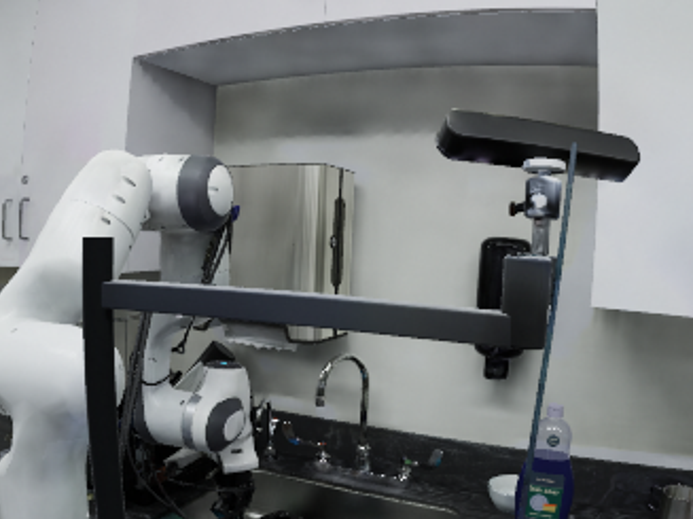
Q1. need distance point column 304, row 229 to point column 537, row 109
a) 0.79 m b) 0.39 m c) 0.56 m d) 0.28 m
A1. c

Q2. Length of the straight line joining point column 465, row 511 and point column 691, row 405?
a) 0.38 m b) 0.27 m c) 0.75 m d) 0.53 m
A2. d

Q3. Of point column 465, row 511 and point column 234, row 66, which lies nearer to the camera?
a) point column 234, row 66 b) point column 465, row 511
A3. b

Q4. Next, the distance between point column 234, row 66 and point column 234, row 371.
a) 0.27 m b) 0.45 m c) 0.75 m
A4. c

Q5. Compare the depth of point column 234, row 371 and point column 433, row 517; which is closer to the camera?
a) point column 433, row 517 b) point column 234, row 371
A5. b

Q6. How far away does point column 537, row 109 sit from the point where this was shot?
a) 1.24 m b) 2.49 m
A6. a

Q7. Could you estimate how far point column 691, row 405 is from the camera?
a) 0.66 m b) 1.10 m
A7. b

